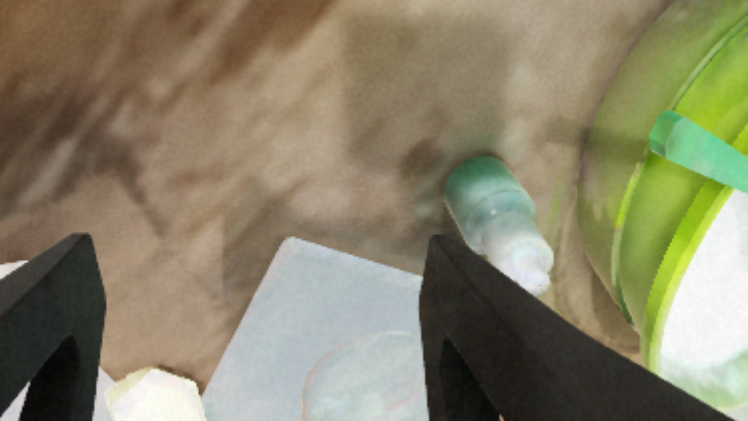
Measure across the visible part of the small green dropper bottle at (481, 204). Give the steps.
Physical span ≈ 2.3 cm
Edge pixels: (455, 222), (518, 180)
Span in pixels = √((518 - 455)² + (222 - 180)²) = 76 px
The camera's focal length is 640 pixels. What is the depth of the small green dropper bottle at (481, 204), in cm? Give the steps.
Distance = focal length · physical span / span in pixels = 640 · 2.3 / 76 = 19.4 cm
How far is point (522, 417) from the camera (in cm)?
5.3
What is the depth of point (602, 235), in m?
0.191
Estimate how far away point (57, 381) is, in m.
0.078
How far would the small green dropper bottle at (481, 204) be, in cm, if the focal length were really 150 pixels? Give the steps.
Distance = focal length · physical span / span in pixels = 150 · 2.3 / 76 = 4.5 cm
